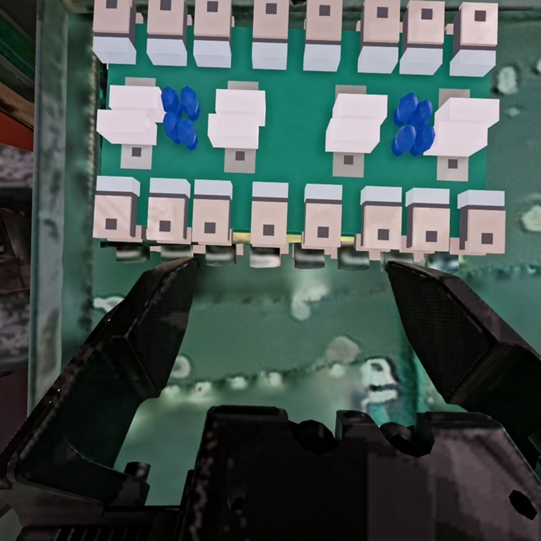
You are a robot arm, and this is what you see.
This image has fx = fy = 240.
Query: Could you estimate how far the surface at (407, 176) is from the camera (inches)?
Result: 4.1
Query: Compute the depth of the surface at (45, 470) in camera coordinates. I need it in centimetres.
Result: 3.9
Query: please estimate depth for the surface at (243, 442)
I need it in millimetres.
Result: 25
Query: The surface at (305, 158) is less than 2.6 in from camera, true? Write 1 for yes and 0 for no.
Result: 0
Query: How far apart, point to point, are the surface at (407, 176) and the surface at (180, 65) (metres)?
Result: 0.110
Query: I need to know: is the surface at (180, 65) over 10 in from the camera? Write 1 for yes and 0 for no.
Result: 0
